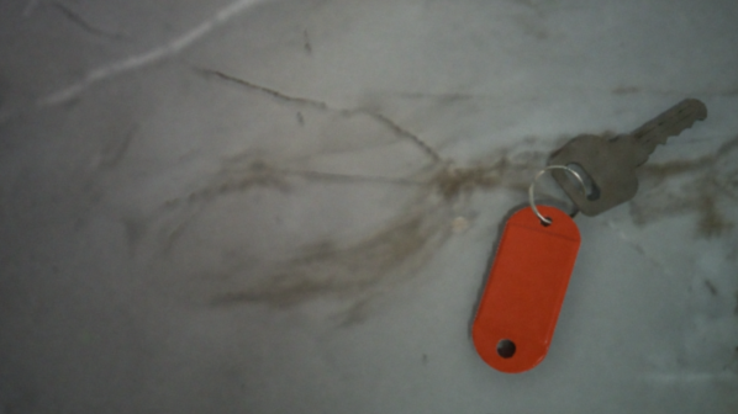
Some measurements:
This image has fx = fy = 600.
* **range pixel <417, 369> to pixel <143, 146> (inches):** 4.7
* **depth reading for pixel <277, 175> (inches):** 7.8
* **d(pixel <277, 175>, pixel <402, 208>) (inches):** 1.7
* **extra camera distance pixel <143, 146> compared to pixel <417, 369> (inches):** 1.3
